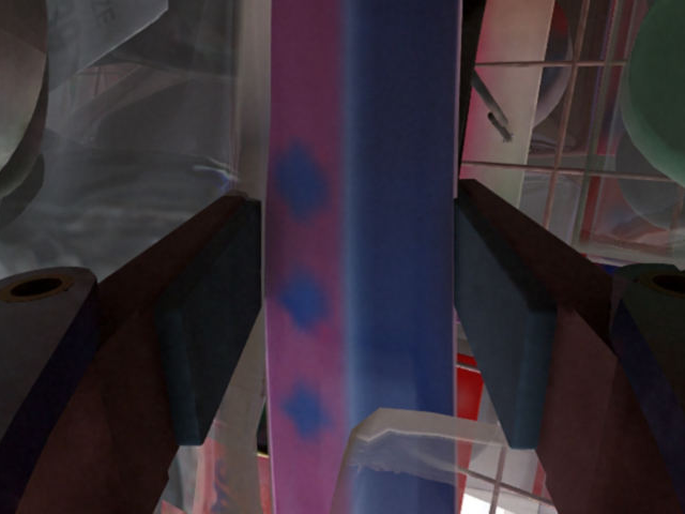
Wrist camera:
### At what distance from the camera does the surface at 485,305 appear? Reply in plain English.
The surface at 485,305 appears at a camera distance of 70 millimetres.

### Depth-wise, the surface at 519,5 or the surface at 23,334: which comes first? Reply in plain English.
In the comparison between the surface at 519,5 and the surface at 23,334, the closer to the camera is the surface at 23,334.

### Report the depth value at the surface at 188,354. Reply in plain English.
The image puts the surface at 188,354 at a depth of 56 millimetres.

